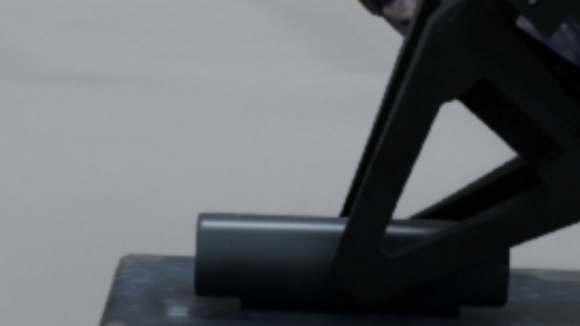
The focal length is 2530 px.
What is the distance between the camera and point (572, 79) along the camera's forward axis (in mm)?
702

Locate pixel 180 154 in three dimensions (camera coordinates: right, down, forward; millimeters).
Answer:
(-53, -4, 1219)

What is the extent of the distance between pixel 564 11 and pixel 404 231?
0.089 meters

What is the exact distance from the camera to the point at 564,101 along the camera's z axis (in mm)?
641

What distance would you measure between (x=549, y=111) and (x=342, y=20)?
3.020ft

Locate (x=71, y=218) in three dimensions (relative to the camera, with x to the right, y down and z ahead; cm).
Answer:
(-9.6, 2.4, 110.6)

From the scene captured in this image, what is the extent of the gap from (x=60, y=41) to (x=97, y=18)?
8.0cm

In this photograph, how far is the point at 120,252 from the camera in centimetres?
104.6

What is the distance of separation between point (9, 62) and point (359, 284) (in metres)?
0.822

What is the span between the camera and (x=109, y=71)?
1430 mm

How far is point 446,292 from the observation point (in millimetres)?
678

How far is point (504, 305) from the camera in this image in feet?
2.244

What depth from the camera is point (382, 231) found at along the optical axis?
66.6 cm

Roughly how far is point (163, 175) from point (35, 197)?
65 millimetres

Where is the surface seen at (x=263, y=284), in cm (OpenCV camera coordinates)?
(-0.7, 3.3, 67.8)

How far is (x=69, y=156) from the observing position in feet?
4.016

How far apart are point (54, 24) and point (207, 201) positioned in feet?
1.598

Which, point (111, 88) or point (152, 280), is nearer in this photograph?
point (152, 280)

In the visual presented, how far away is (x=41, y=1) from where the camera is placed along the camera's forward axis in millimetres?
1680
